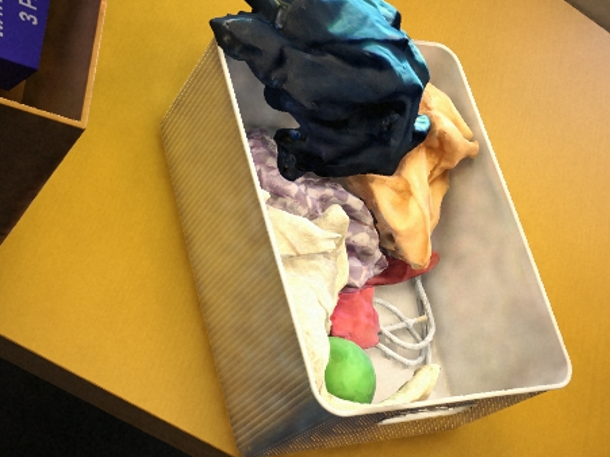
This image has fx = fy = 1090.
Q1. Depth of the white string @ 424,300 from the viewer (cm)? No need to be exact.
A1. 116 centimeters.

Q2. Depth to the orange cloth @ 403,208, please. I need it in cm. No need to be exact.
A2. 108 centimeters.

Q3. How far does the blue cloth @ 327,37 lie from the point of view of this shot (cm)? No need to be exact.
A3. 97 centimeters.

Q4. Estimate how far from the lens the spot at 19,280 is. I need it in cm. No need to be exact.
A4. 95 centimeters.

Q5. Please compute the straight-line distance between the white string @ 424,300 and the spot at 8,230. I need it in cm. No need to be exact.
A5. 48 centimeters.

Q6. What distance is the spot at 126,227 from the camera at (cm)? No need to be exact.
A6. 104 centimeters.

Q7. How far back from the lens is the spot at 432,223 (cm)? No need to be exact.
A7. 112 centimeters.

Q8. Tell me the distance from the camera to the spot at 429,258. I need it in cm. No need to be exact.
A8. 111 centimeters.

